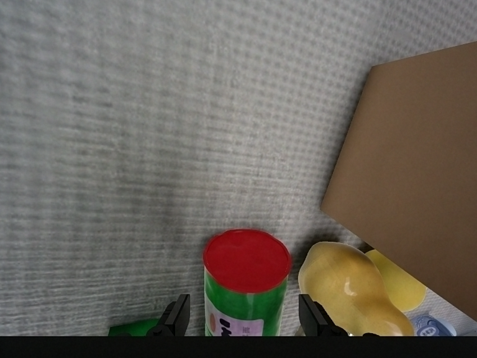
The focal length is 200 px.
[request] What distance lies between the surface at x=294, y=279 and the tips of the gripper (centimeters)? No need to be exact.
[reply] 9 cm.
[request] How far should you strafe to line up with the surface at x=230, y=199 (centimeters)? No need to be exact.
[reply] 1 cm left.
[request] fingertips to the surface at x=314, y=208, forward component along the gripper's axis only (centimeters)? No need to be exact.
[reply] 4 cm.
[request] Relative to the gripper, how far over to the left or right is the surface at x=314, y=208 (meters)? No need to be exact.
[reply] 0.07 m right.
